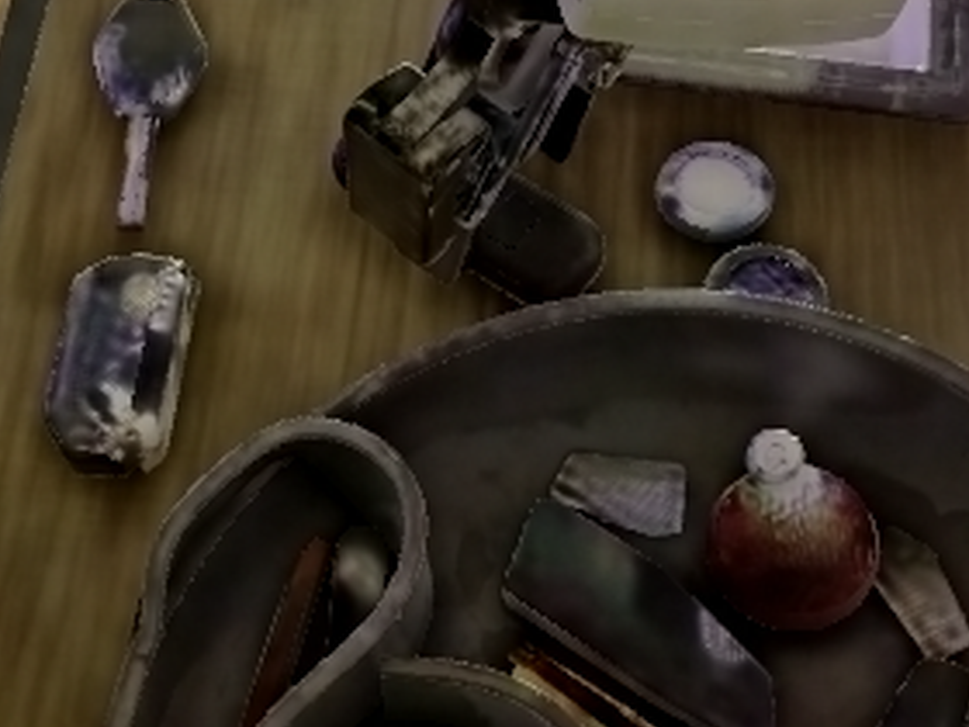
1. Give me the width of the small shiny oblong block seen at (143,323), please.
~3.6 centimeters
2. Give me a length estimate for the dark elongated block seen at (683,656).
~8.0 centimeters
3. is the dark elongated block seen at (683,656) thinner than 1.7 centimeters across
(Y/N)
N
